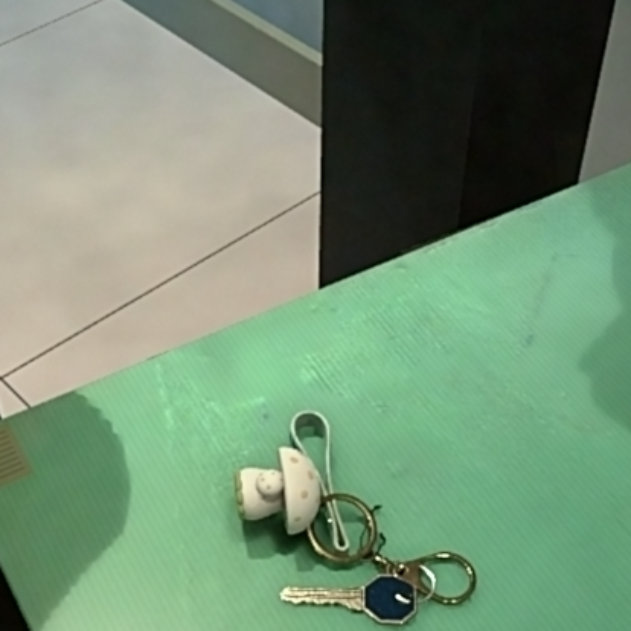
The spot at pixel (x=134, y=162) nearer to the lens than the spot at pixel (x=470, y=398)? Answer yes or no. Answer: No
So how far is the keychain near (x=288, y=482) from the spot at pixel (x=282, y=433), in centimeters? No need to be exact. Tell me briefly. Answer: approx 6 centimeters
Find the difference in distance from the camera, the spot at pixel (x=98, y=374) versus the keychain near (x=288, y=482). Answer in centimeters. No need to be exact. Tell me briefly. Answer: Around 93 centimeters deeper.
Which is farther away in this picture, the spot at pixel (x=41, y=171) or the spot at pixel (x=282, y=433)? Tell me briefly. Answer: The spot at pixel (x=41, y=171).
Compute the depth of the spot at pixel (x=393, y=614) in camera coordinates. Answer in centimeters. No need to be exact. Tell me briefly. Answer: Looks like 52 centimeters.
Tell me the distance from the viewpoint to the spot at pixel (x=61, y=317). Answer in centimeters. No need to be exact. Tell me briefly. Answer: Estimated at 152 centimeters.
